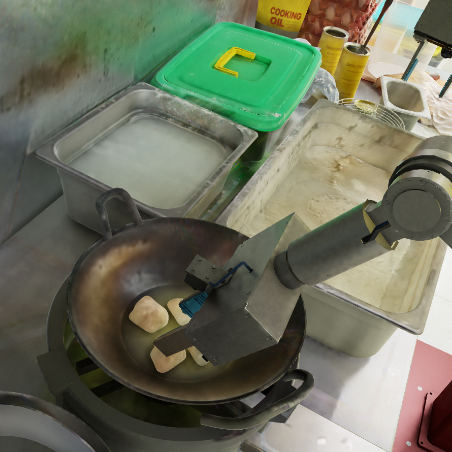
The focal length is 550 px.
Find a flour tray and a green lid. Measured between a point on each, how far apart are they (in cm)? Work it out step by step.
Flour tray: pixel (326, 114), depth: about 113.6 cm
Green lid: pixel (245, 84), depth: about 112.8 cm
Gap across the image: about 18.0 cm
Depth gap = 113.6 - 112.8 = 0.8 cm
Straight-line distance = sqrt(gap across the image^2 + depth gap^2) = sqrt(18.0^2 + 0.8^2) = 18.0 cm
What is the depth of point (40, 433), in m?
0.58
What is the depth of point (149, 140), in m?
1.02
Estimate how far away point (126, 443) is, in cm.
57.7
